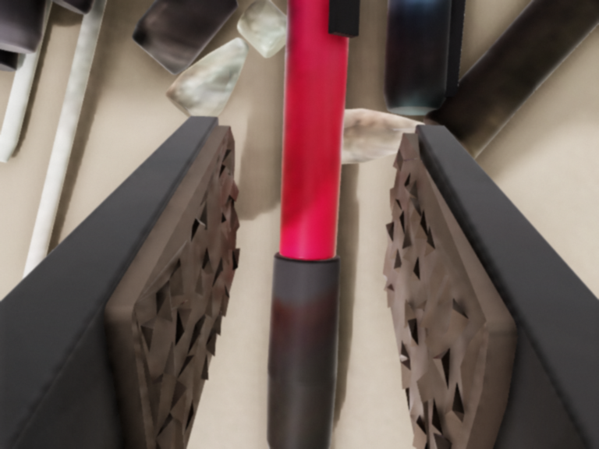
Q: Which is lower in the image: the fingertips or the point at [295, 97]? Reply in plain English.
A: The fingertips are lower in the image.
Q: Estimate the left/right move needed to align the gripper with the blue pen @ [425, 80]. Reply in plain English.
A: Maybe 0.7 in right.
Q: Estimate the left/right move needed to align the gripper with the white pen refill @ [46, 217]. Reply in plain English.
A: Maybe 1.9 in left.
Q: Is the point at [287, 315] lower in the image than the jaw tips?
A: Yes.
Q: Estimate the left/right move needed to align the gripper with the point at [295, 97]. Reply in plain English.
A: Maybe 0.1 in left.
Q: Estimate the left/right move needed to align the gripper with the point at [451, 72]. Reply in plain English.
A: Maybe 0.9 in right.
